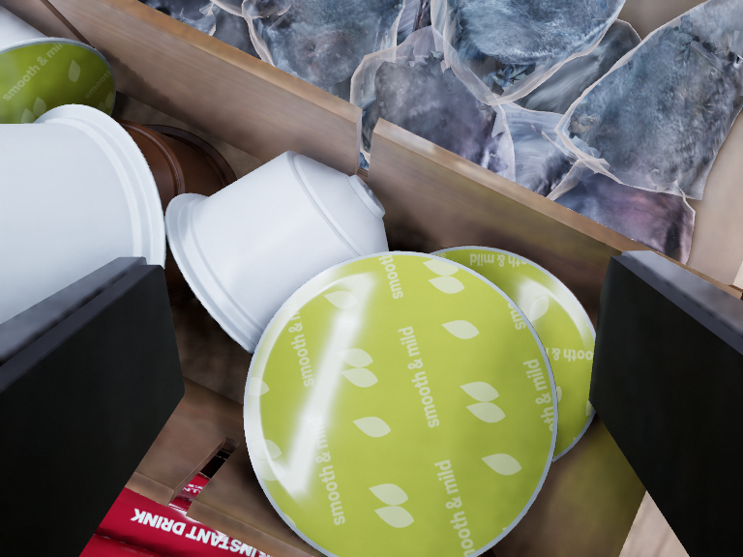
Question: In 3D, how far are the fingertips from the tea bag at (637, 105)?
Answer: 6.9 cm

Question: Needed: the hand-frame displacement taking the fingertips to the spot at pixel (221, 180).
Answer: 4.7 cm left, 1.0 cm up and 7.4 cm forward

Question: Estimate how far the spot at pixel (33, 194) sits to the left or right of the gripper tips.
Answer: 5.8 cm left

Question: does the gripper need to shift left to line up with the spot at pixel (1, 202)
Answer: yes

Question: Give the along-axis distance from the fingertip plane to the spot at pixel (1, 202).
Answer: 0.7 cm

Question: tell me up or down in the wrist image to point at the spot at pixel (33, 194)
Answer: up

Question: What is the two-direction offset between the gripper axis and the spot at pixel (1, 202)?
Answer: 6.0 cm left and 1.8 cm up

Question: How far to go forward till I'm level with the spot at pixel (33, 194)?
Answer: 1.2 cm

